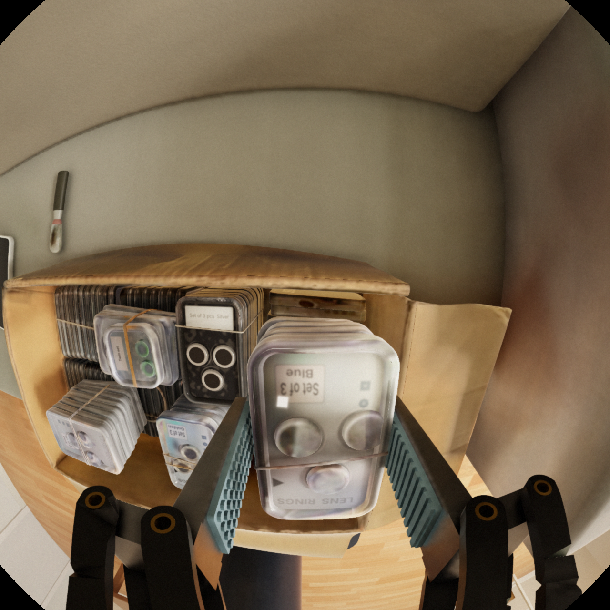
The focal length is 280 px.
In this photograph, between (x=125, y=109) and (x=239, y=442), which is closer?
(x=239, y=442)

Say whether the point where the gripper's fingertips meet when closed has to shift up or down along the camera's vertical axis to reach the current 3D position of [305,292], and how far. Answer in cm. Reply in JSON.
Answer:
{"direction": "up", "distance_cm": 6.1}

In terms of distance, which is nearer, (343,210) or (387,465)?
(387,465)

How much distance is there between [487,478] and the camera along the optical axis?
9.91 inches

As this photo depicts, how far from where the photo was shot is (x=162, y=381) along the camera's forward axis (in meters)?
0.195

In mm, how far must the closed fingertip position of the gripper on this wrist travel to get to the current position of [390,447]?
34

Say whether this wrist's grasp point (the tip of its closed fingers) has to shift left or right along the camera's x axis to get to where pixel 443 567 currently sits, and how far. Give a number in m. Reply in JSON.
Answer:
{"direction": "right", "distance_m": 0.030}

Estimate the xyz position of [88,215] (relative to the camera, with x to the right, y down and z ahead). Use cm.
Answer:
(-28.0, -11.6, 26.6)

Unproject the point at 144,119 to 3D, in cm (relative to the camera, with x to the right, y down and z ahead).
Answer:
(-19.8, -22.8, 24.6)

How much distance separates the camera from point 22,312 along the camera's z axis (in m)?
0.183

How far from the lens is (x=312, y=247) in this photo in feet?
0.908

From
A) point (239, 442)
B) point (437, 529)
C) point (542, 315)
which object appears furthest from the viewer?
point (542, 315)

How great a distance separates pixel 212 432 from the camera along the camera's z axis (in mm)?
196

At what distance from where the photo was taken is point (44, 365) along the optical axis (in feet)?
0.704

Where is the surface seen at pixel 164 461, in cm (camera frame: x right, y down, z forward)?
(-16.5, 18.3, 25.8)

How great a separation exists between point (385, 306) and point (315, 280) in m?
0.070

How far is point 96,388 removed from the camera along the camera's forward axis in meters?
0.224

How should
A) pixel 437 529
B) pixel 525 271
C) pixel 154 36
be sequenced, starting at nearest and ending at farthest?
pixel 437 529, pixel 154 36, pixel 525 271

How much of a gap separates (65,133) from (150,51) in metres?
0.196

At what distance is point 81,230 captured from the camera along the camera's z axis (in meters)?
0.270

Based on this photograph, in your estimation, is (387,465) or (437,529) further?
(387,465)

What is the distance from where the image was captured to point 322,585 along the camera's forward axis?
1008mm

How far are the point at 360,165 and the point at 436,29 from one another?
0.547 ft

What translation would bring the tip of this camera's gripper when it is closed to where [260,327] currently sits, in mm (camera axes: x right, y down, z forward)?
(-49, -28, 157)

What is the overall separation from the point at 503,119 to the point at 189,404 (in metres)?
0.477

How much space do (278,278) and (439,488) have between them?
0.133m

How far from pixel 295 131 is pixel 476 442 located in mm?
457
